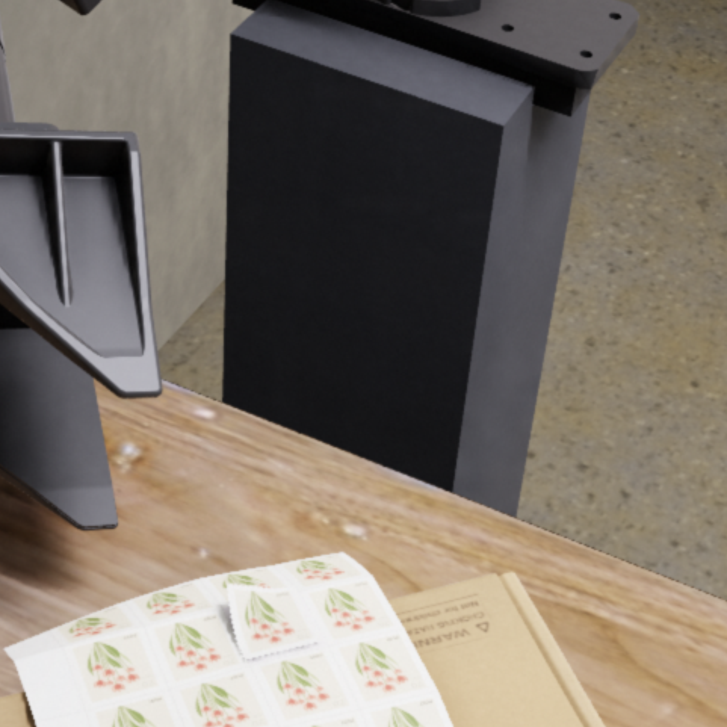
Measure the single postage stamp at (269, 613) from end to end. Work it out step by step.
Actual size ≈ 2.1 cm
Edges: (232, 622), (303, 605)
Apparent size = √((303 − 232)² + (622 − 605)²) = 73 px
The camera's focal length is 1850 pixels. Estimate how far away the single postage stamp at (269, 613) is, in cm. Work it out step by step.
Distance from the camera = focal length × actual size / apparent size = 1850 × 2.1 / 73 = 53.2 cm
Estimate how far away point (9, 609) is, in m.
0.595
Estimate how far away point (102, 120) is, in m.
1.680
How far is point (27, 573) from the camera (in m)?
0.607
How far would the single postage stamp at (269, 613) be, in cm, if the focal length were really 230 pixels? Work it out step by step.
Distance from the camera = focal length × actual size / apparent size = 230 × 2.1 / 73 = 6.6 cm
